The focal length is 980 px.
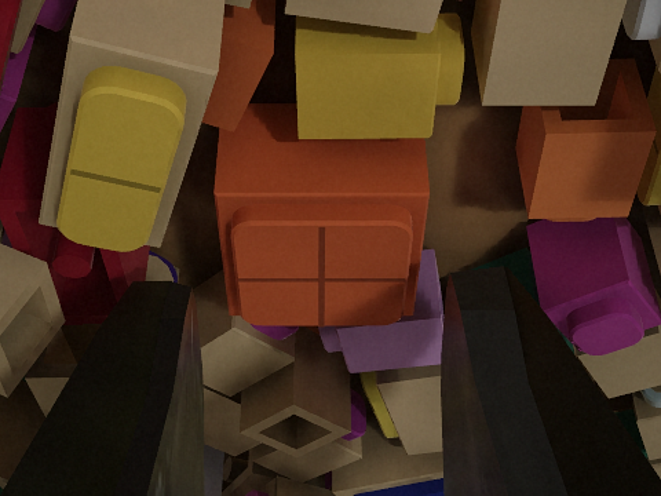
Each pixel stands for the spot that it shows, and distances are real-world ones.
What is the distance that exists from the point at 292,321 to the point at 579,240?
1.02 inches

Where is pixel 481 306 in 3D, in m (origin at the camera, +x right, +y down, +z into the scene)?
(0.010, 0.004, 0.068)

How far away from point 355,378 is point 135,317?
4.9 centimetres

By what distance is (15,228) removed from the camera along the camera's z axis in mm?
71

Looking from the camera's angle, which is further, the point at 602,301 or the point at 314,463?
the point at 314,463

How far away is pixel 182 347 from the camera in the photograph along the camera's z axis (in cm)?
6.5

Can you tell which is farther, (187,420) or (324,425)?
(324,425)

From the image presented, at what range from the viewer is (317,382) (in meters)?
0.10

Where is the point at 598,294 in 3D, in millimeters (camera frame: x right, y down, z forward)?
(22, 4, 81)

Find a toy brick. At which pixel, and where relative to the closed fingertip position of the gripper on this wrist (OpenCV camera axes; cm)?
(124,163), offset (-1.1, -1.8, -2.5)

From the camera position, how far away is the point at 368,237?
72mm

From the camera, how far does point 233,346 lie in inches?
3.56

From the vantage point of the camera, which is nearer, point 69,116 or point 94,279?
point 69,116

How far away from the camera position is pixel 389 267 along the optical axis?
0.247 feet

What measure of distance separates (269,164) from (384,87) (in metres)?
0.01

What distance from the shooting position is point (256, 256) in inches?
2.92

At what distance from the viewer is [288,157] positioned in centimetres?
7.4

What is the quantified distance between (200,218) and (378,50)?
31 mm
